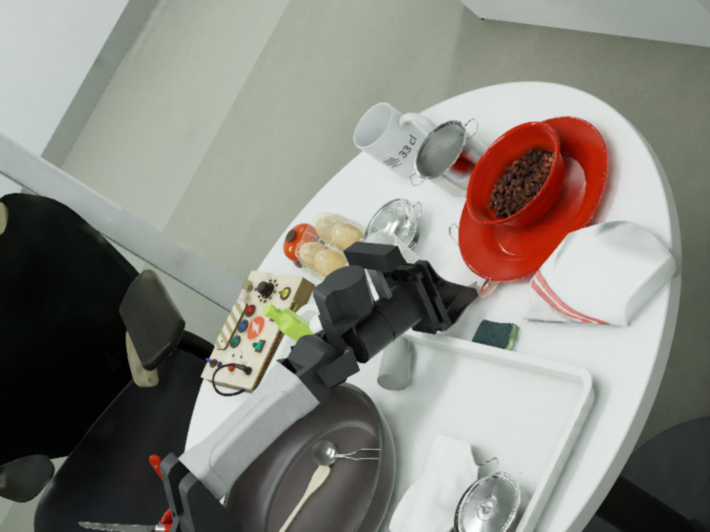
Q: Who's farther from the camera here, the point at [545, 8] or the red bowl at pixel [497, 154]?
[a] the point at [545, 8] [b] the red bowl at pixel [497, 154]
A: [a] the point at [545, 8]
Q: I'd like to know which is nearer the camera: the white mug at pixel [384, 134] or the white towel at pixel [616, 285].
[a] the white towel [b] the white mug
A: [a] the white towel
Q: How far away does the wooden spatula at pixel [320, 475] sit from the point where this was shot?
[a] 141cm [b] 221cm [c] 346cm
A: [b] 221cm
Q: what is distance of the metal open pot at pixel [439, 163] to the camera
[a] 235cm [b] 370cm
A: [a] 235cm
